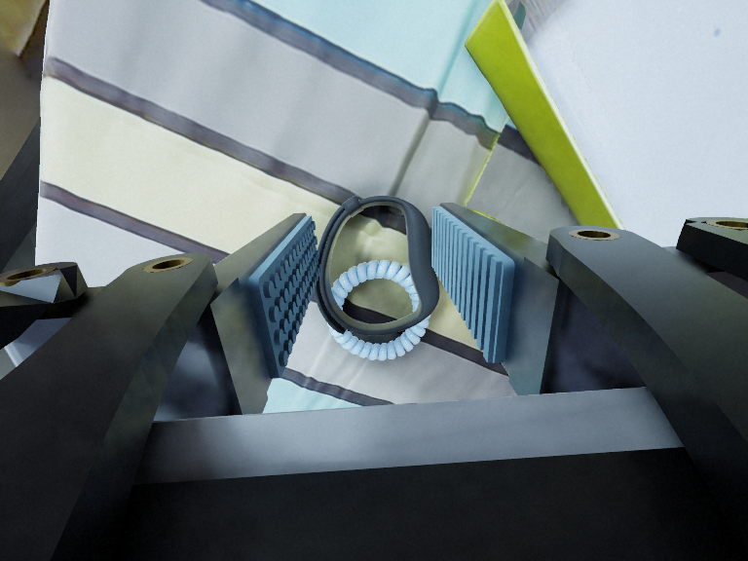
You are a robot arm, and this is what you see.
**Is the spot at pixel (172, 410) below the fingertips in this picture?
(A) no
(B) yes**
B

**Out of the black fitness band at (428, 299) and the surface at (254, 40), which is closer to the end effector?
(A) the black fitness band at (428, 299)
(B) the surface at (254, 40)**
A

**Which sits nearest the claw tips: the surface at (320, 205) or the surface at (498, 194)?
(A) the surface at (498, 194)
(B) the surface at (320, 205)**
B

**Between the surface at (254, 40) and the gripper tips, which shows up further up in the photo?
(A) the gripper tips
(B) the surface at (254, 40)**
B

